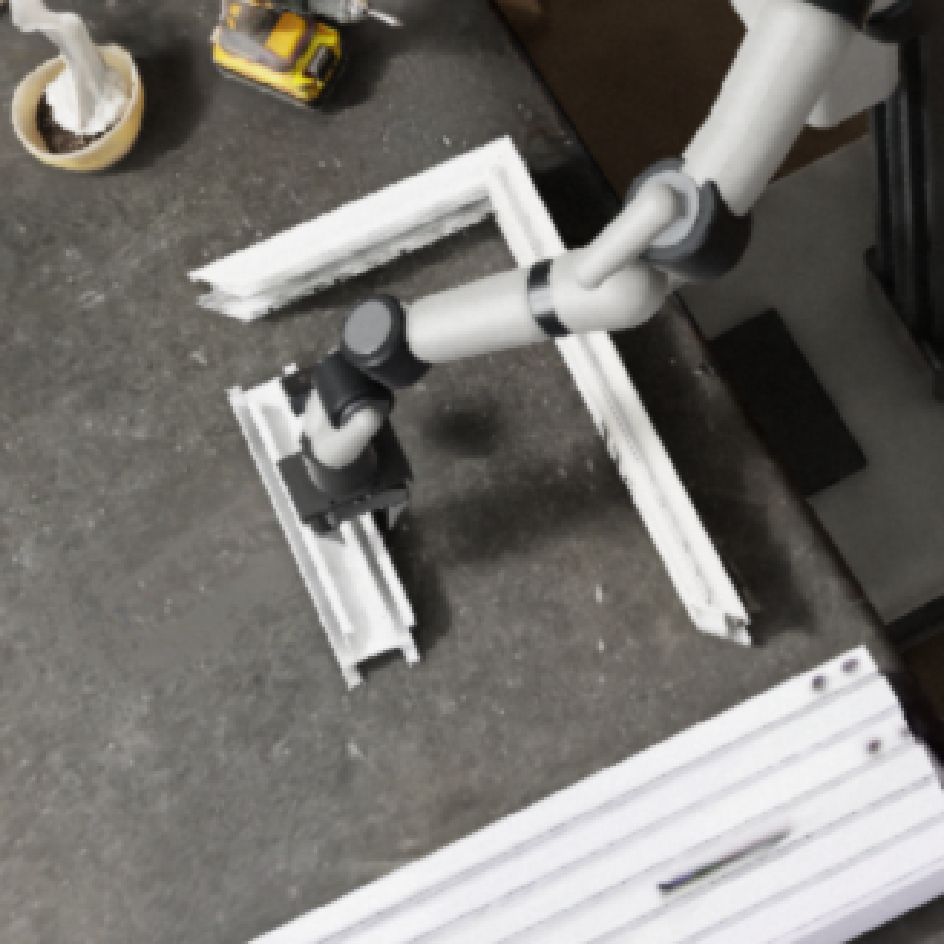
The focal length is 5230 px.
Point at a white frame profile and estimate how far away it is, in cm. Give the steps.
Location: (329, 237)
Edge pixels: (244, 319), (537, 193)
Span in the image = sqrt((537 - 244)^2 + (319 - 193)^2) = 319 px
True span: about 28.1 cm
Depth = focal length * true span / span in the image = 5230 * 28.1 / 319 = 460.7 cm
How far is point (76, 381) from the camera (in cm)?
458.1
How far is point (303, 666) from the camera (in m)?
4.459
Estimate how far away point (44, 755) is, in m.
4.446
